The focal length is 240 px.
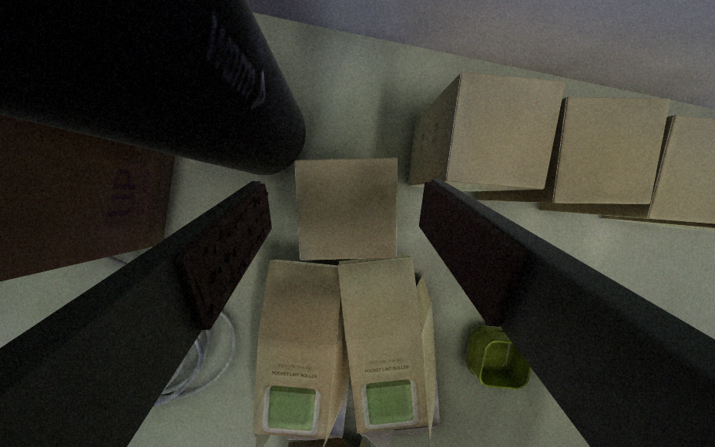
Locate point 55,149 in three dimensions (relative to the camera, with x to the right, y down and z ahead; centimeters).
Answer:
(-13.1, -3.2, 9.7)

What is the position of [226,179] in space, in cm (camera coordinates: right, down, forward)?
(-10.0, -3.3, 17.7)

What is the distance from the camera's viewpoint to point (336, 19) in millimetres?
162

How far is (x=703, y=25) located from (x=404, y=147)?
0.149 meters

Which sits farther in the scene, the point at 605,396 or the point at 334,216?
the point at 334,216

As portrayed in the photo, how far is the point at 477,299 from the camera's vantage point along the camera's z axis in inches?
2.33

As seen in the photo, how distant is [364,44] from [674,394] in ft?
0.682

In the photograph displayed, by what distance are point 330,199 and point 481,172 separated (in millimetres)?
74

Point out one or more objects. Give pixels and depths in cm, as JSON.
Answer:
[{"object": "coiled charger cable", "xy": [189, 380], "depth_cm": 17.7}, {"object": "open cream box", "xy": [298, 356], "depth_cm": 14.7}]

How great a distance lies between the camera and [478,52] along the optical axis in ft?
0.567

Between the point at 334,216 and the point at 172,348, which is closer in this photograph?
the point at 172,348

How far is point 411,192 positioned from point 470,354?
14.0 cm

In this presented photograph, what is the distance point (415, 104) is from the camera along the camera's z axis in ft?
0.594

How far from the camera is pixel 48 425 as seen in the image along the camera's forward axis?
0.023 meters

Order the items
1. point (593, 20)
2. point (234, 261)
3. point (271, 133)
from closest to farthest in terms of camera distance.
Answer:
point (234, 261) → point (271, 133) → point (593, 20)

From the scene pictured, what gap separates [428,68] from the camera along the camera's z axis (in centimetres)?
17.9

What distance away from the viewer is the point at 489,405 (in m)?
0.214

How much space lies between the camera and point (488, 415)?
0.215m
